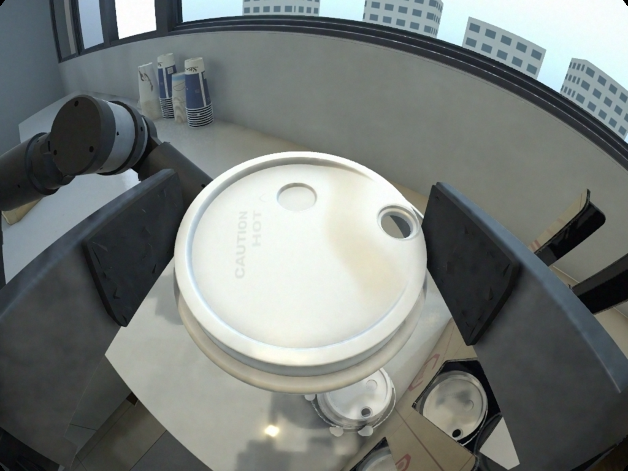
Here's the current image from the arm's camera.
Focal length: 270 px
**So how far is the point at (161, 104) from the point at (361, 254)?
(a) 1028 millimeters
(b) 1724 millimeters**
a

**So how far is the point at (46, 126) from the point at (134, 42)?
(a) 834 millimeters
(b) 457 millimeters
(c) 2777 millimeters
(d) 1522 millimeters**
a

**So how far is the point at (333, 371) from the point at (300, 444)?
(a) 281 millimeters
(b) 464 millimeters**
a

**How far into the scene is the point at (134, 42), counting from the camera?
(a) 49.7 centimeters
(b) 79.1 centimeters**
b

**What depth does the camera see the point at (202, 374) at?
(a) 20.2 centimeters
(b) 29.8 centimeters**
b

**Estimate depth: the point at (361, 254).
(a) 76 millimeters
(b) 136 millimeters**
a

